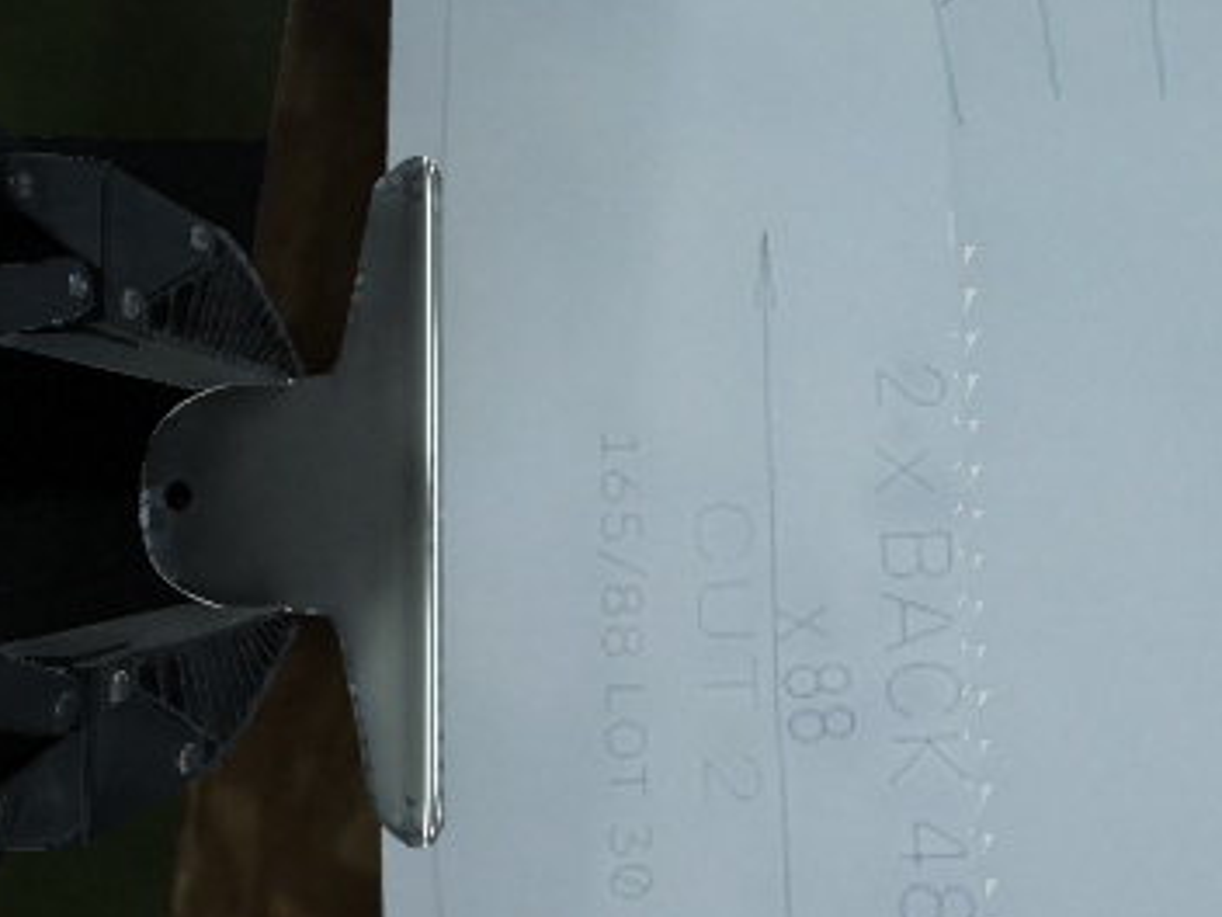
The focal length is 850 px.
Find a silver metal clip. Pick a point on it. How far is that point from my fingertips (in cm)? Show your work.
Where the fingertips would meet: at (257, 495), depth ~ 19.4 cm
Silver metal clip: at (293, 453), depth ~ 18.1 cm
Ahead = object depth - fingertip depth = 18.1 - 19.4 = -1.3 cm
Right of the fingertips ~ 1.2 cm
Down from the fingertips ~ -1.0 cm
Total distance = sqrt(ahead**2 + right**2 + down**2) = sqrt((-1.3)**2 + 1.2**2 + (-1.0)**2) = 2.0 cm
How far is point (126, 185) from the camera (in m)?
0.13
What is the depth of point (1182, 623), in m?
0.18
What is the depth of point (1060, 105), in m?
0.19
